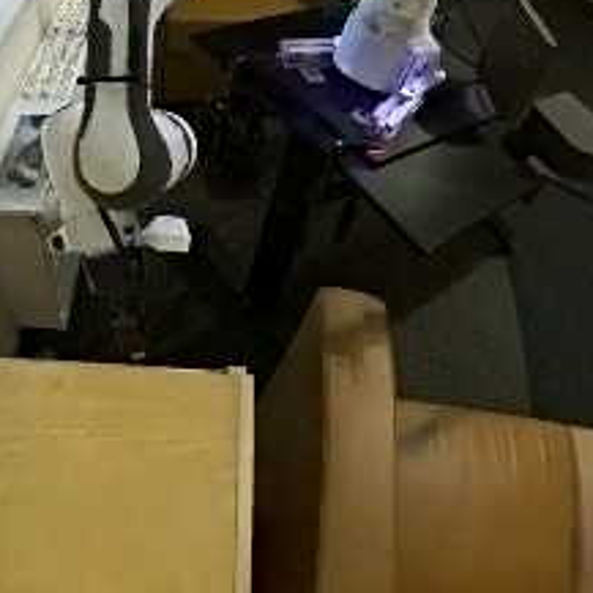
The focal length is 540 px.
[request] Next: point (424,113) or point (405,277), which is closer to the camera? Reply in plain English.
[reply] Point (424,113) is nearer the lens.
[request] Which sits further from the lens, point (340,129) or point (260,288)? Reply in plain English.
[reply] Point (260,288), by depth.
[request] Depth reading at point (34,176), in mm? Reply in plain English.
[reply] Maybe 863 millimeters.
